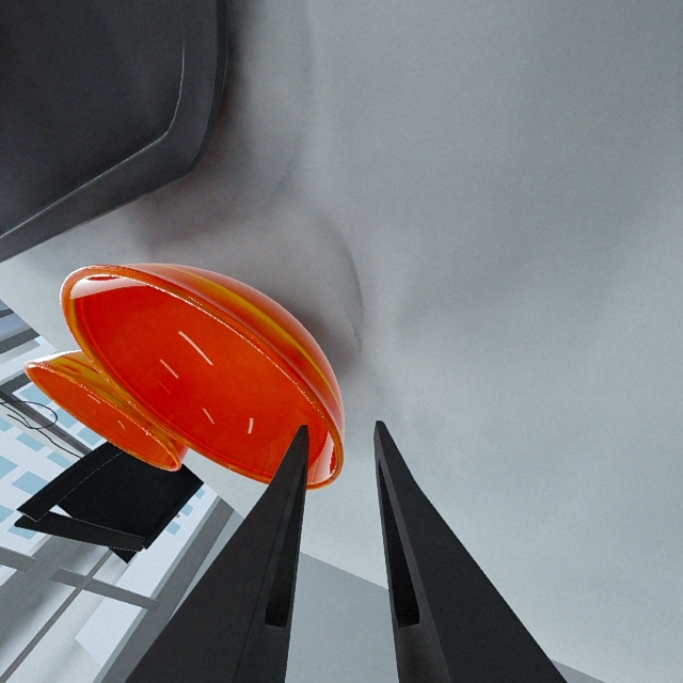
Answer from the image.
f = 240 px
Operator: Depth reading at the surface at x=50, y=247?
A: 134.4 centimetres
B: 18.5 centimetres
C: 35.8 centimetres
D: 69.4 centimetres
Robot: B
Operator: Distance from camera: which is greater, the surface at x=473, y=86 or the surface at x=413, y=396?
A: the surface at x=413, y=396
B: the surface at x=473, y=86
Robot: A
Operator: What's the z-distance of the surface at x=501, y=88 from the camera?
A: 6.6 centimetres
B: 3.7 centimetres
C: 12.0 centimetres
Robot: A
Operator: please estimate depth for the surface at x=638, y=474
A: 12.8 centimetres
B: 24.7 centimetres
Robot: A
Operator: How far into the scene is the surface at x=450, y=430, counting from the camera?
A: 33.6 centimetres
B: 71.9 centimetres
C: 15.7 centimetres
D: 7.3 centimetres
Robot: C
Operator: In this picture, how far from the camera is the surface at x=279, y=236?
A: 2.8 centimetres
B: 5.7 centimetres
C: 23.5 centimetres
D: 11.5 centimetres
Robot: D
